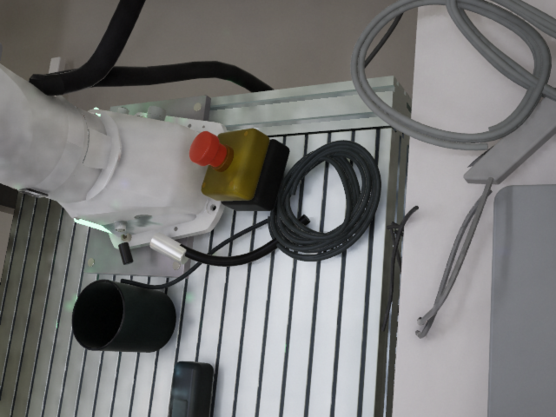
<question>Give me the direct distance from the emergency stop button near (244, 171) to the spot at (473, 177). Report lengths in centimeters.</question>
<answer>25.2 centimetres.</answer>
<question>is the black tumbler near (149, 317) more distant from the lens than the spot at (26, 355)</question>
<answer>No.</answer>
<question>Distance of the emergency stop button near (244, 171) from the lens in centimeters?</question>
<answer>66.9 centimetres.</answer>
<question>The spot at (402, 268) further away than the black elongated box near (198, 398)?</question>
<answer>No.</answer>
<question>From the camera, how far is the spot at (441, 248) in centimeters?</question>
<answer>53.1 centimetres.</answer>
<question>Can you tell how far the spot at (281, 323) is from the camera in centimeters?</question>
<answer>70.0 centimetres.</answer>
